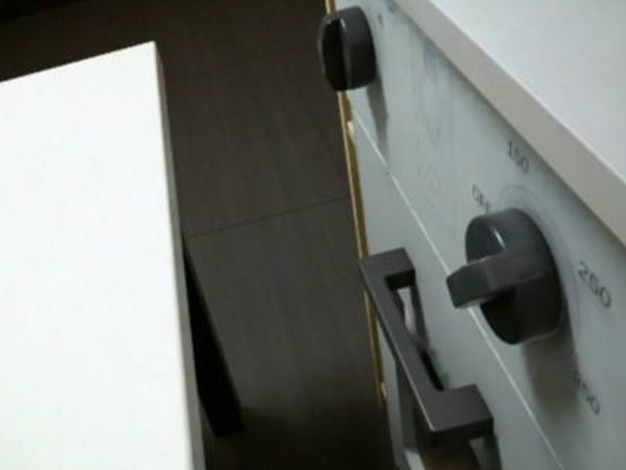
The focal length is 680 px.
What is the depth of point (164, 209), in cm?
36.3
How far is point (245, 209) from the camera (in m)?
1.102
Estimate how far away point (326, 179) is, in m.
1.117
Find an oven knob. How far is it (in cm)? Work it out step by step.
Pixel: (525, 311)
Edges: (486, 213), (518, 343)
Apparent size = √((518 - 486)² + (343 - 213)²) = 134 px
True size ≈ 3.8 cm
Depth = focal length × true size / apparent size = 680 × 3.8 / 134 = 19.3 cm
